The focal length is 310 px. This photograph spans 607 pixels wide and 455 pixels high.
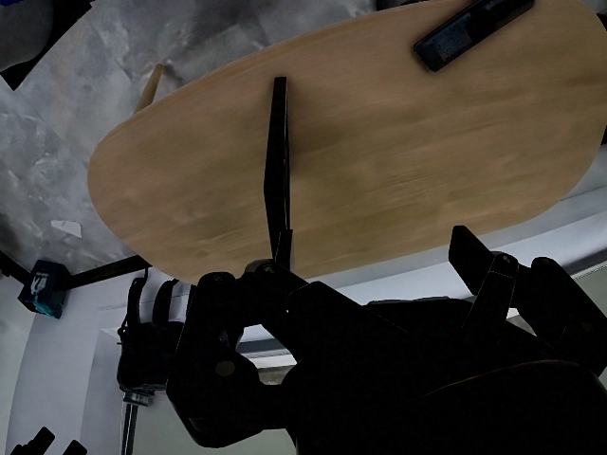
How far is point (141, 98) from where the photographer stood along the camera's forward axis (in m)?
0.58

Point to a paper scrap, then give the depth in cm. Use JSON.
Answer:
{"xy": [70, 227], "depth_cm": 119.0}

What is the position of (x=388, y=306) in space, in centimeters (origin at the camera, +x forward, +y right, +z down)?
(9.4, 2.7, 2.5)

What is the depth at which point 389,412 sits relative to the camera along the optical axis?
0.04m

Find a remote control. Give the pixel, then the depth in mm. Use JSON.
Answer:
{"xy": [443, 43], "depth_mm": 295}

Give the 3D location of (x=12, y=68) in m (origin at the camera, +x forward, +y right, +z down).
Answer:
(0.264, -0.422, -0.231)

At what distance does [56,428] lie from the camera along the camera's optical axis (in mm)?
882

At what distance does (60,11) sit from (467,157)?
2.035 ft

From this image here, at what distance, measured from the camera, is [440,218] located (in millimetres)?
556

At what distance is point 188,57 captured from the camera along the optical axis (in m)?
0.70

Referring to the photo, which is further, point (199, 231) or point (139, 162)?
point (199, 231)

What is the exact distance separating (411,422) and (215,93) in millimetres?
395

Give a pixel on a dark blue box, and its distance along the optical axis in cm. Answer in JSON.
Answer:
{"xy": [45, 288], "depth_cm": 129.4}

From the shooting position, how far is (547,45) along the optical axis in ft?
0.92

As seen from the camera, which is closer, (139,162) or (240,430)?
(240,430)

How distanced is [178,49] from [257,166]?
509 millimetres

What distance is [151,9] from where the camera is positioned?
22.71 inches

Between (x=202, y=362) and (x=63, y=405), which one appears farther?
(x=63, y=405)

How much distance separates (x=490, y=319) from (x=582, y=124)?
0.57 metres

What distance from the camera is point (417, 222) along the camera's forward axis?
0.56 m

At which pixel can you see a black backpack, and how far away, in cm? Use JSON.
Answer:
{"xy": [156, 360], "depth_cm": 88.3}
